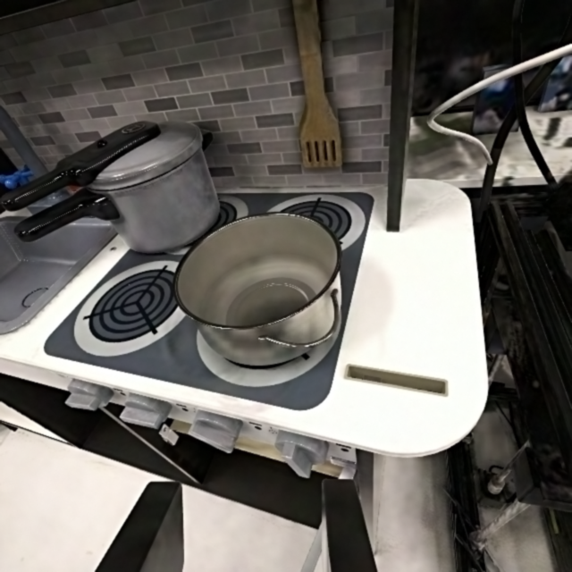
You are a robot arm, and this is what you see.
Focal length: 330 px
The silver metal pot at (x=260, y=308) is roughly 0.11 m across.
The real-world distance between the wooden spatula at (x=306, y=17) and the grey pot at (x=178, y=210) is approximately 0.20 m.
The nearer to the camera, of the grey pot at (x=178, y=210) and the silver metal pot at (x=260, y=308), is the silver metal pot.
